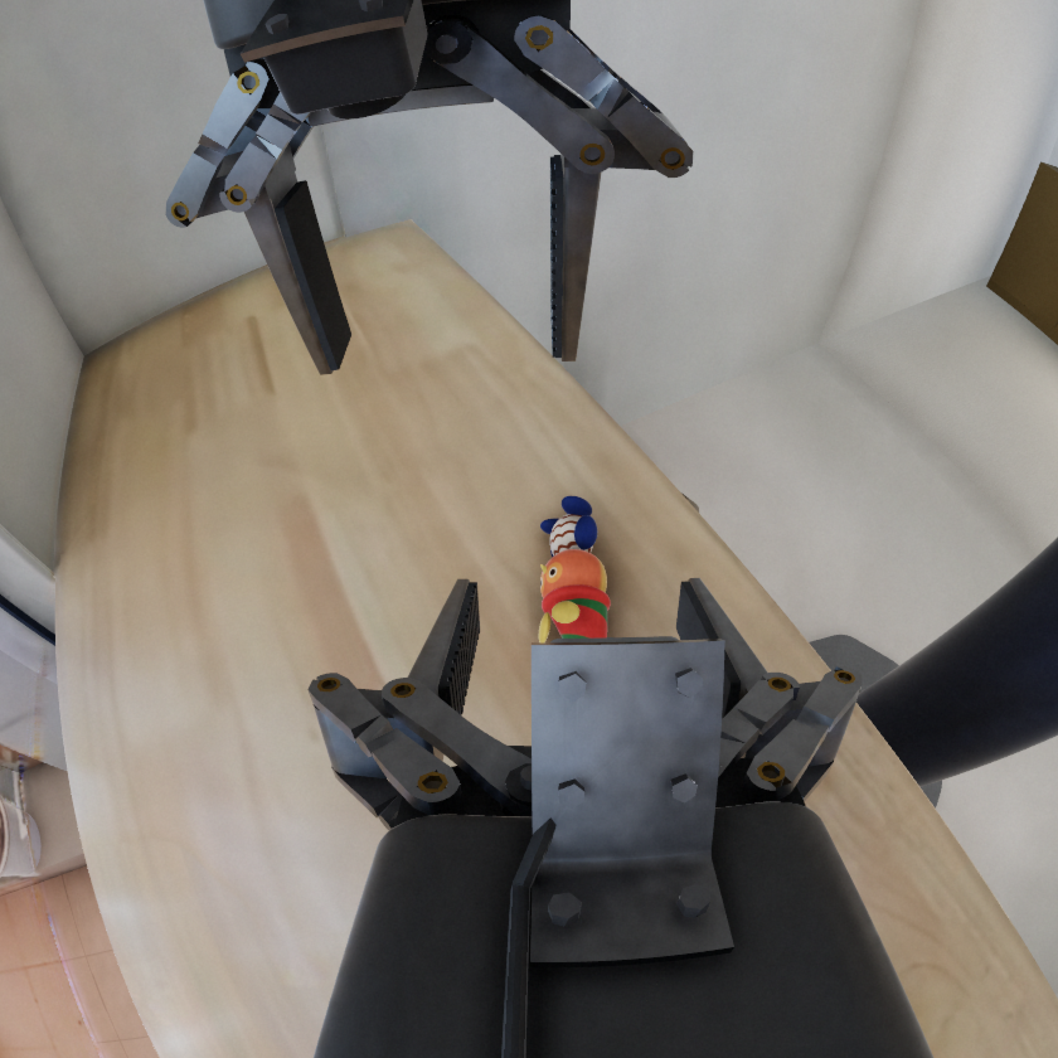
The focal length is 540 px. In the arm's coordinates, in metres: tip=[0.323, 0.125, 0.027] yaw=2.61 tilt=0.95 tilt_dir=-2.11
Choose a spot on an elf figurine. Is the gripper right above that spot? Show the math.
Elf figurine: pixel (582, 606)
Where the gripper would land: (575, 614)
Offset right in the picture ~ 0.003 m
Offset up in the picture ~ 0.008 m
Picture right, in the arm's axes = (cos(yaw), sin(yaw)) = (cos(2.61), sin(2.61)) = (-0.862, 0.507)
Picture up, in the arm's axes = (-sin(yaw), cos(yaw)) = (-0.507, -0.862)
Move = offset right * picture right + offset up * picture up = 0.003 * (-0.862, 0.507) + 0.008 * (-0.507, -0.862) = (-0.007, -0.005) m
Goal = tip + move = (0.323, 0.125) + (-0.007, -0.005) = (0.316, 0.120) m
Length of the move = sqrt((-0.007)**2 + (-0.005)**2) = 0.009 m
Lined up (within 0.02 m)? 0.009 < 0.02, so yes
